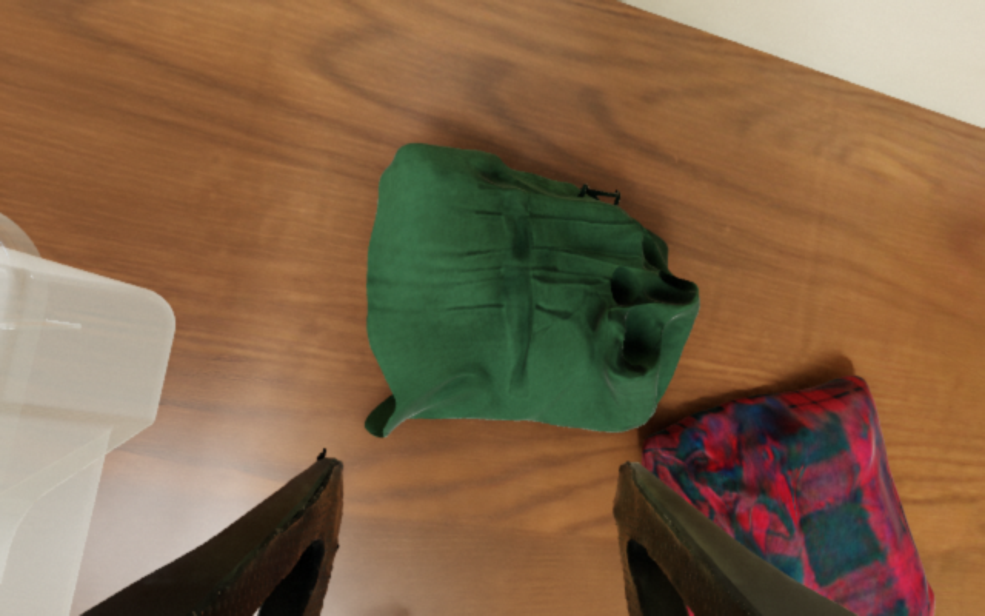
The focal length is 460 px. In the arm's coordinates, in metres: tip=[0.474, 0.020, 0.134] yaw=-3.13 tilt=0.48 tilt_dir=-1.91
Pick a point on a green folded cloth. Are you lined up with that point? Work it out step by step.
Green folded cloth: pixel (531, 311)
Where the gripper would land: (431, 392)
Gap right in the image ≈ 0.049 m
Gap up in the image ≈ 0.042 m
Image right, in the arm's axes = (cos(yaw), sin(yaw)) = (cos(-3.13), sin(-3.13)) = (-1.000, -0.012)
Image up, in the arm's axes = (-sin(yaw), cos(yaw)) = (0.012, -1.000)
Move = gap right × image right + gap up × image up = 0.049 × (-1.000, -0.012) + 0.042 × (0.012, -1.000) = (-0.048, -0.043) m
Target = tip + move = (0.474, 0.020) + (-0.048, -0.043) = (0.426, -0.023) m
Length of the move = √((-0.048)² + (-0.043)²) = 0.064 m
Lined up (within 0.02 m)? 0.064 ≥ 0.02, so no
